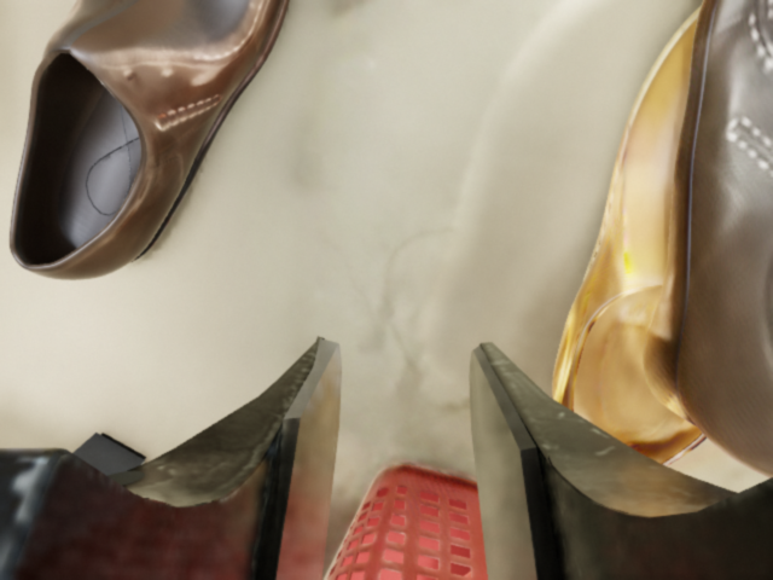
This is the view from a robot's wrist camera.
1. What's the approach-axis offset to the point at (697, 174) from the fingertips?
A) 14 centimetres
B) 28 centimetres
A)
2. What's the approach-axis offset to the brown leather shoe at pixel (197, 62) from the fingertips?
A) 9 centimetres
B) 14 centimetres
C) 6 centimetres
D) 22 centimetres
D)
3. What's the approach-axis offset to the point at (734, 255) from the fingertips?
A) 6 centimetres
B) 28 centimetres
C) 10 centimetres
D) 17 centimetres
C)
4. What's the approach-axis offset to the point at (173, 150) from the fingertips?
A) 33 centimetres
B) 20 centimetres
B)
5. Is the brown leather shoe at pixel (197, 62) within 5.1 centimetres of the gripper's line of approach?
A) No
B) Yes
A)
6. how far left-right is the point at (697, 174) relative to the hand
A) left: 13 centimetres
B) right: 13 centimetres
B)
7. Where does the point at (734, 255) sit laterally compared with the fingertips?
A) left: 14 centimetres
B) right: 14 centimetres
B)
